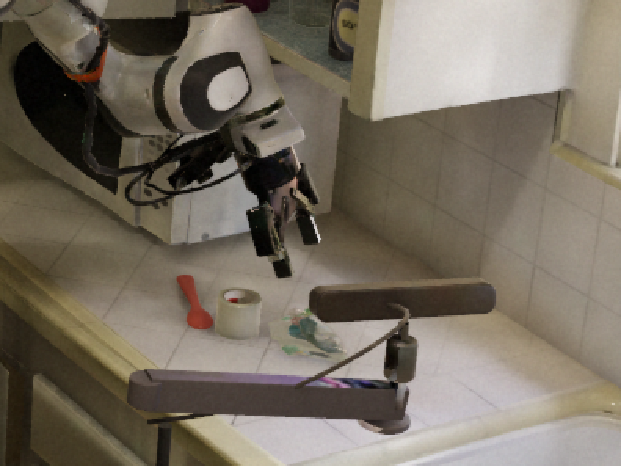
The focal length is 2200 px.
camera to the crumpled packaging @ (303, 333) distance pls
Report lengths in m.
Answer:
roughly 2.79 metres
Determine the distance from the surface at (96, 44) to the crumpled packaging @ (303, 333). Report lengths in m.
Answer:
roughly 0.46 metres
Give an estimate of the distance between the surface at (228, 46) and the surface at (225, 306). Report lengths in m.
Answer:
roughly 0.36 metres
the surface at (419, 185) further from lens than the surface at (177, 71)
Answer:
yes
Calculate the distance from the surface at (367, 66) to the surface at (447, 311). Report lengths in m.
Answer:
roughly 0.60 metres
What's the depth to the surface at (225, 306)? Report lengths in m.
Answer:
roughly 2.79 metres
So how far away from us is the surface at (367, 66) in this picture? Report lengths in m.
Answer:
roughly 2.58 metres
